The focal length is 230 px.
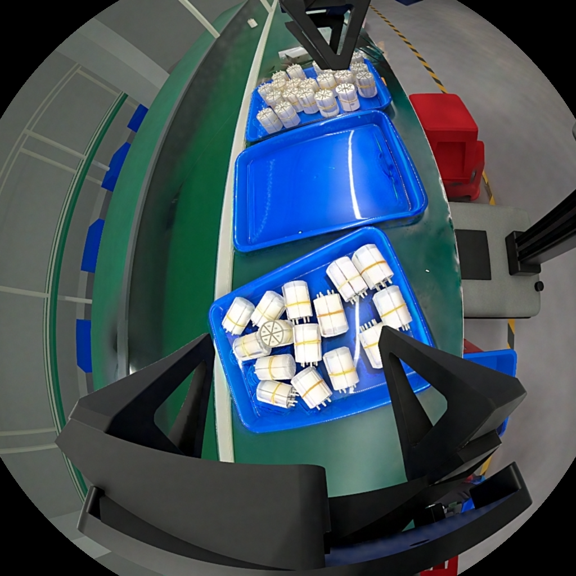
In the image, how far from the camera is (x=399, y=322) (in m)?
0.269

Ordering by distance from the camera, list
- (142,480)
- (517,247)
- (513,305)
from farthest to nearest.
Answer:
(513,305)
(517,247)
(142,480)

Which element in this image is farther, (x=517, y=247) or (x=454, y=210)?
(x=454, y=210)

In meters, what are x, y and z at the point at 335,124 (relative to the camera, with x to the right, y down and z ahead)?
(0.095, -0.327, 0.371)

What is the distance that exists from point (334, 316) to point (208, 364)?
0.743ft

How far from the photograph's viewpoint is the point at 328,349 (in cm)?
33.9

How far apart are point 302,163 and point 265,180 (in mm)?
84

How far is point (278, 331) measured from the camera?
0.319 m

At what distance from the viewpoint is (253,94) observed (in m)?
0.478

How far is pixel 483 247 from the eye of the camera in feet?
2.142

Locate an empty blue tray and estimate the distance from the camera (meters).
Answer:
(366, 143), 0.358 meters

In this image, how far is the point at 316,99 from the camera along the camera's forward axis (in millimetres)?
351

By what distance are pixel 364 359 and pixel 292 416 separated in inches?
6.02

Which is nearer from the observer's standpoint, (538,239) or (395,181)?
(395,181)

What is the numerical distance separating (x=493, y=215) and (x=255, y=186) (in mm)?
933

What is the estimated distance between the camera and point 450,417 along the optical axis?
52mm

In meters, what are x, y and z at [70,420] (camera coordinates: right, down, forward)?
(-0.059, 0.036, 0.035)

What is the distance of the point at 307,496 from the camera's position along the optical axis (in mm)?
28
